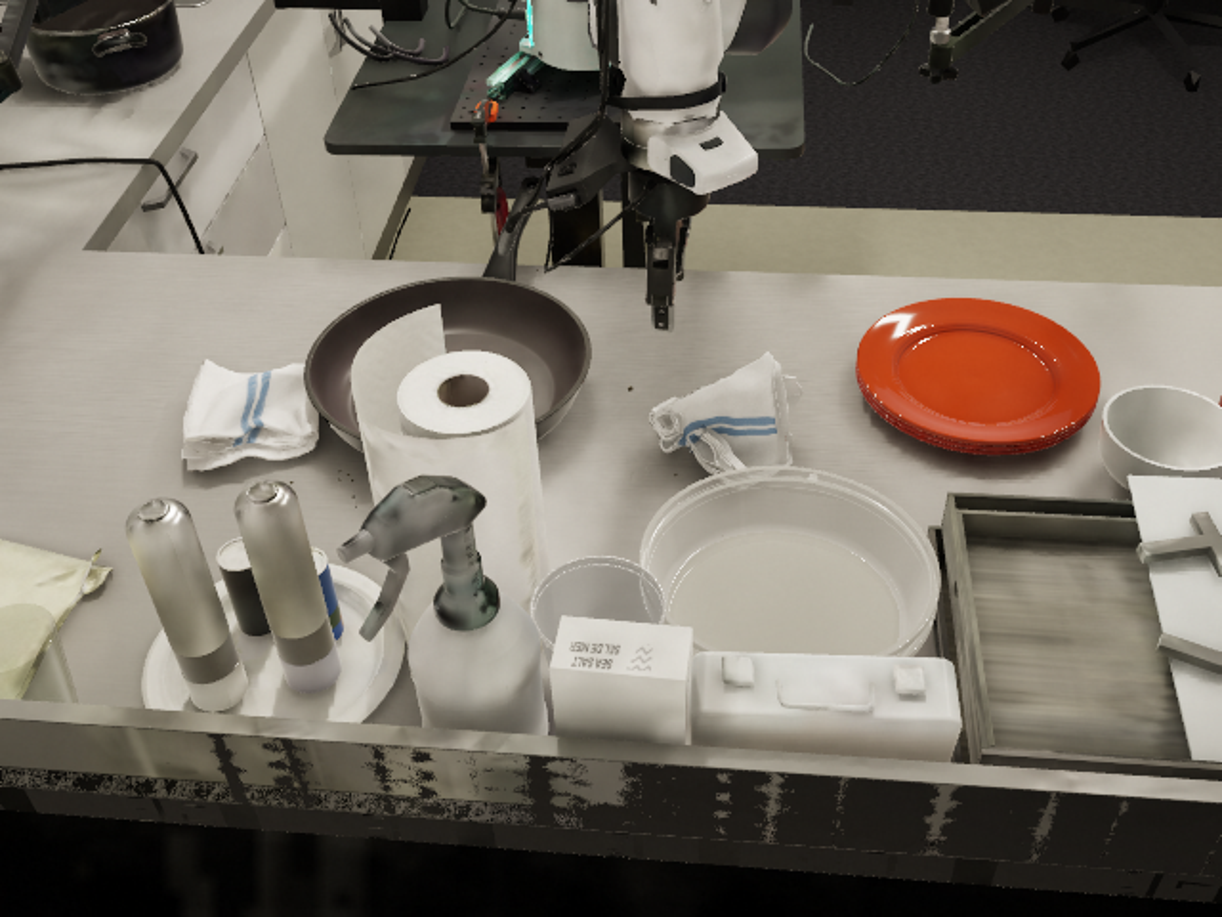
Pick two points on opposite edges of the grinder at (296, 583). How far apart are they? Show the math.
Actual span ≈ 4.9 cm
Opposite edges: (259, 594), (318, 577)
Apparent span = √((318 − 259)² + (594 − 577)²) = 61 px
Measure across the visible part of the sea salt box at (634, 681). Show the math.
Actual span ≈ 10.3 cm
Opposite edges: (549, 675), (690, 685)
Apparent span = √((690 − 549)² + (685 − 675)²) = 141 px
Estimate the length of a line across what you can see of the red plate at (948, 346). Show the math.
Actual span ≈ 25.9 cm
Opposite edges: (857, 371), (1099, 371)
Apparent span = 1099 − 857 = 242 px
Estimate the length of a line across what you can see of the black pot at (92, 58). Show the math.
Actual span ≈ 22.7 cm
Opposite edges: (36, 69), (181, 38)
Apparent span = √((181 − 36)² + (69 − 38)²) = 148 px
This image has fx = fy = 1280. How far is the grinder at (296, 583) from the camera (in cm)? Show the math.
Depth = focal length × actual span / apparent span = 1280 × 4.9 / 61 = 102.8 cm
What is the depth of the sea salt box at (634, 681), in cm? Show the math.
Depth = focal length × actual span / apparent span = 1280 × 10.3 / 141 = 93.5 cm
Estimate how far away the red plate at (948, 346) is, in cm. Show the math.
Depth = focal length × actual span / apparent span = 1280 × 25.9 / 242 = 137.0 cm
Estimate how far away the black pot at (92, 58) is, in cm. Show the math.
Depth = focal length × actual span / apparent span = 1280 × 22.7 / 148 = 196.3 cm
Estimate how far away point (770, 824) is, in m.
1.024
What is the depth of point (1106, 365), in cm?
144.9
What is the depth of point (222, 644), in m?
1.082
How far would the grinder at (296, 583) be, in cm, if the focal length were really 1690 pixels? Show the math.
Depth = focal length × actual span / apparent span = 1690 × 4.9 / 61 = 135.8 cm
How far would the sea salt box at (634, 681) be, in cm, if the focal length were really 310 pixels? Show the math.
Depth = focal length × actual span / apparent span = 310 × 10.3 / 141 = 22.6 cm
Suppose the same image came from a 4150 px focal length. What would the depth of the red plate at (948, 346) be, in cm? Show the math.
Depth = focal length × actual span / apparent span = 4150 × 25.9 / 242 = 444.2 cm
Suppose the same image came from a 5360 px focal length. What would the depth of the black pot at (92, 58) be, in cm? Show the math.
Depth = focal length × actual span / apparent span = 5360 × 22.7 / 148 = 822.1 cm
